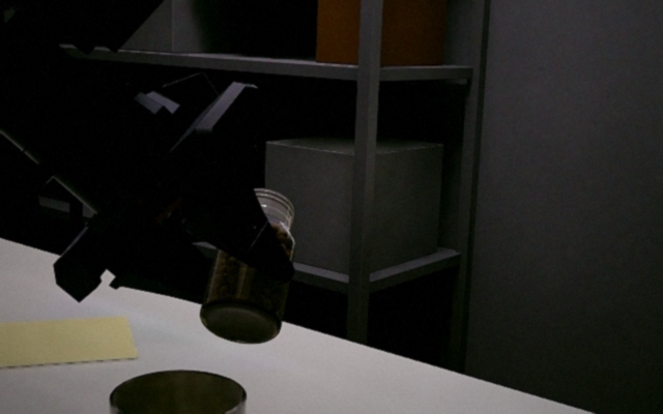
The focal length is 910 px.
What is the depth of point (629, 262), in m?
1.87
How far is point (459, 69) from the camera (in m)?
1.96
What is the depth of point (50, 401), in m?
0.70
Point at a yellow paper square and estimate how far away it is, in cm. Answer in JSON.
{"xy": [32, 344], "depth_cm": 81.8}
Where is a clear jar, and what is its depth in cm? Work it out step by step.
Pixel: (256, 298)
Edges: (205, 290), (284, 310)
Size in pixels = √((284 − 205)² + (310 − 290)²) = 81 px
True size ≈ 4.7 cm
Depth = focal length × true size ÷ size in pixels = 910 × 4.7 ÷ 81 = 52.8 cm
